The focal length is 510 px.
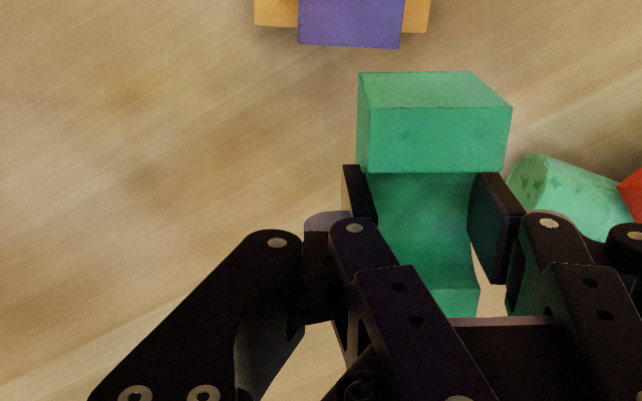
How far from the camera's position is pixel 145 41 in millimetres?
236

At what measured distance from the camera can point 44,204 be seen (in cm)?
27.4

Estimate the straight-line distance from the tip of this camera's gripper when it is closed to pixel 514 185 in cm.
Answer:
12.4

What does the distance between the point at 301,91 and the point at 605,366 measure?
7.84 inches

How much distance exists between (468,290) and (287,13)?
134 millimetres

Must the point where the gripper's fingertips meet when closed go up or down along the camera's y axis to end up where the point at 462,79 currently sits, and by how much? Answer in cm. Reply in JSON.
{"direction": "up", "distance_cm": 3.2}

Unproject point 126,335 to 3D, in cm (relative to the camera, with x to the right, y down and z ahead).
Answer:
(-12.2, 8.5, 32.0)

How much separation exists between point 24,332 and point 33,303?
0.025 m

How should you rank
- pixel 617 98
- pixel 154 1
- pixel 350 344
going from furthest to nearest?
pixel 617 98 → pixel 154 1 → pixel 350 344

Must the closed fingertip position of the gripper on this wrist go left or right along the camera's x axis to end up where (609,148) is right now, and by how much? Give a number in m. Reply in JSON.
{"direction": "right", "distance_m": 0.124}

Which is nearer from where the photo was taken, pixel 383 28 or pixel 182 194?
pixel 383 28

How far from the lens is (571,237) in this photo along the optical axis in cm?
11.4

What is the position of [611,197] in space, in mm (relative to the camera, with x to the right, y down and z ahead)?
(141, -1, 248)

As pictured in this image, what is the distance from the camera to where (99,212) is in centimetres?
27.8

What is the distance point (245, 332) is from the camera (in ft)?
0.308

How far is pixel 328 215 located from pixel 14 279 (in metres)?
0.245

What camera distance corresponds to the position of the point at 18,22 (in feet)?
0.755

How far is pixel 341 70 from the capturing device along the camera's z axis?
0.809ft

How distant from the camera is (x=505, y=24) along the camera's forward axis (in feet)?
0.785

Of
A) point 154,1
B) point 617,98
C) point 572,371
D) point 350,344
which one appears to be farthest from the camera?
point 617,98

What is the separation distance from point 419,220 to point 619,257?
0.061 metres

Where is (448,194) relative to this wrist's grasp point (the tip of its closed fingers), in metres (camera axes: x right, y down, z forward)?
(0.010, 0.002, -0.006)

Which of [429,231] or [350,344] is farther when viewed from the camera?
[429,231]

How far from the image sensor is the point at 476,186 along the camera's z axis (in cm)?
15.2

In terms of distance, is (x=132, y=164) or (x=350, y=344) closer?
(x=350, y=344)

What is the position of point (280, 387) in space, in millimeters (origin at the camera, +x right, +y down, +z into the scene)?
(-28, 127, 348)

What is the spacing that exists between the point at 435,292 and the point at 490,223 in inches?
1.12
